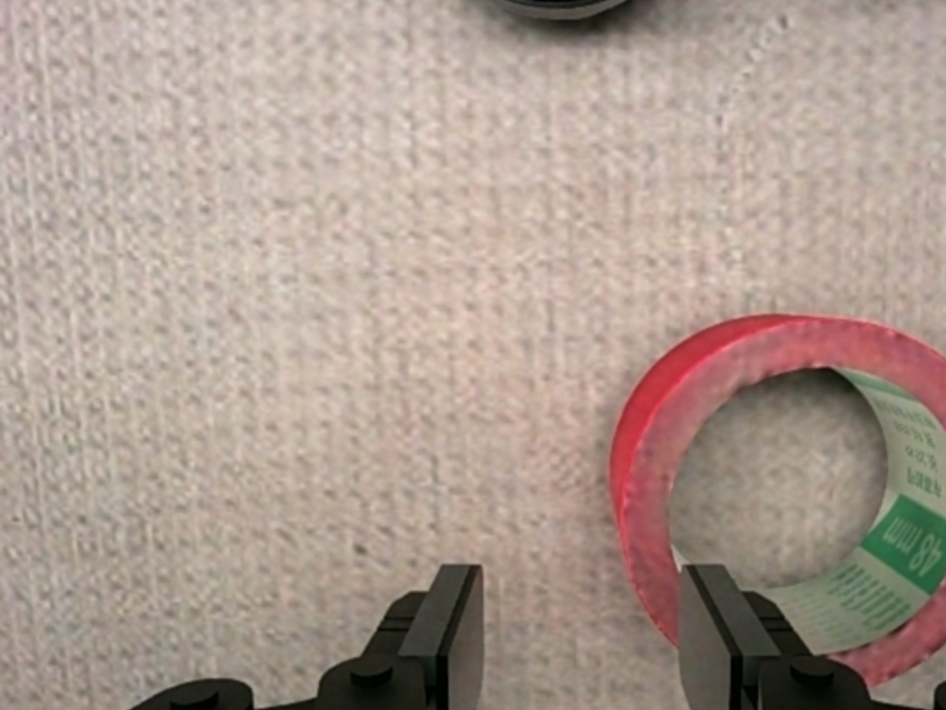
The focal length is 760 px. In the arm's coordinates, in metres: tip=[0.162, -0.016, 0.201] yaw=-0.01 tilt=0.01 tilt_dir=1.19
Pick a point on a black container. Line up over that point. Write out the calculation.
Black container: at (508, 2)
Spot straight below the gripper: (571, 478)
Offset right in the picture ~ -0.018 m
Offset up in the picture ~ 0.135 m
Picture right, in the arm's axes = (cos(yaw), sin(yaw)) = (cos(-0.01), sin(-0.01)) = (1.000, -0.010)
Picture up, in the arm's axes = (-sin(yaw), cos(yaw)) = (0.010, 1.000)
Move = offset right * picture right + offset up * picture up = -0.018 * (1.000, -0.010) + 0.135 * (0.010, 1.000) = (-0.017, 0.135) m
New position = tip + move = (0.162, -0.016) + (-0.017, 0.135) = (0.145, 0.119) m
Length of the move = sqrt((-0.017)**2 + 0.135**2) = 0.136 m
Lined up before moving (within 0.02 m)? 0.136 >= 0.02, so no
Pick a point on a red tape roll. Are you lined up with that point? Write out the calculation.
Red tape roll: at (889, 596)
Spot straight below the gripper: (571, 478)
Offset right in the picture ~ 0.087 m
Offset up in the picture ~ -0.025 m
Picture right, in the arm's axes = (cos(yaw), sin(yaw)) = (cos(-0.01), sin(-0.01)) = (1.000, -0.010)
Picture up, in the arm's axes = (-sin(yaw), cos(yaw)) = (0.010, 1.000)
Move = offset right * picture right + offset up * picture up = 0.087 * (1.000, -0.010) + (-0.025) * (0.010, 1.000) = (0.087, -0.026) m
New position = tip + move = (0.162, -0.016) + (0.087, -0.026) = (0.249, -0.042) m
Length of the move = sqrt(0.087**2 + (-0.026)**2) = 0.091 m
Lined up (within 0.02 m)? 0.091 >= 0.02, so no
